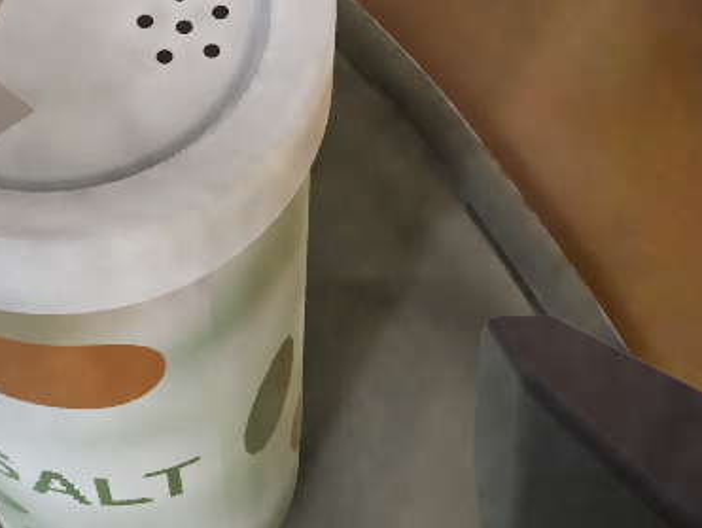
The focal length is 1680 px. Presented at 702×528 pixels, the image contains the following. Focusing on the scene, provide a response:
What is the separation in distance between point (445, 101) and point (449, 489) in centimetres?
5.6

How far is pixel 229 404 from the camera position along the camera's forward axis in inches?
5.94

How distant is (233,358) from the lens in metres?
0.143

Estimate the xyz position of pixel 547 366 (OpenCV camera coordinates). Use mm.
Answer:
(10, 5, 87)

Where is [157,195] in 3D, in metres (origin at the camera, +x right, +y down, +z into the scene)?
(-0.013, -0.005, 0.113)

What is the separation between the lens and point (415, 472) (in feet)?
0.674

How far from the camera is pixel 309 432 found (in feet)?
0.679

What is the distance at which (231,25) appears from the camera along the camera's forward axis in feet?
0.398

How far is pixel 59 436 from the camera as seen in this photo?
146 mm

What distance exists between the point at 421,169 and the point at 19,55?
0.363ft

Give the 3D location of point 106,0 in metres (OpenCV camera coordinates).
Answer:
(-0.018, -0.019, 0.122)

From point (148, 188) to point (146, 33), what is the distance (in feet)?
0.046

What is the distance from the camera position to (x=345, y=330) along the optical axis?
8.41 inches

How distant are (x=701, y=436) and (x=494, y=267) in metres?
0.142

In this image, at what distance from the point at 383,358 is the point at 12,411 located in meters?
0.077

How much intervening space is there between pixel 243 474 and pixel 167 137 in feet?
0.199

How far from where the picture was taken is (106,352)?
5.12 inches

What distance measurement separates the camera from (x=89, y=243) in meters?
0.111
